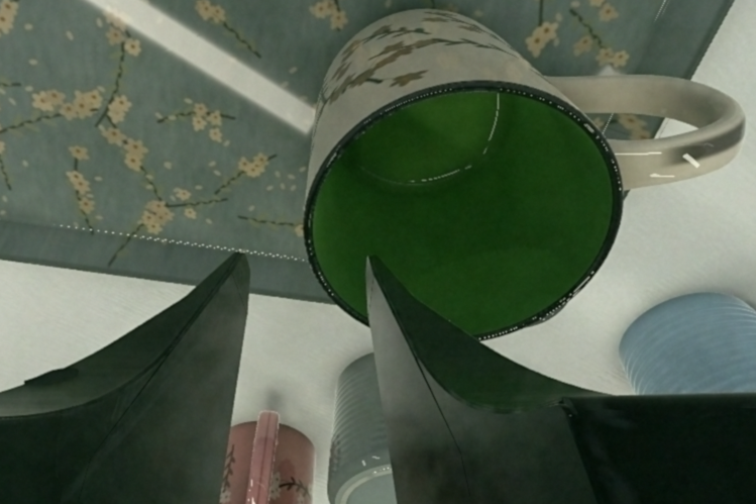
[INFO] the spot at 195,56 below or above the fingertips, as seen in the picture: above
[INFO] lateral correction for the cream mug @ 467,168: right
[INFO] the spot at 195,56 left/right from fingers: 0.057 meters to the left
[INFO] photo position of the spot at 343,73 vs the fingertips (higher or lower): higher
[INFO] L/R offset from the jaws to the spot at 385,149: 0.039 meters to the right
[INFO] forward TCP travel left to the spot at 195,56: 0.134 meters
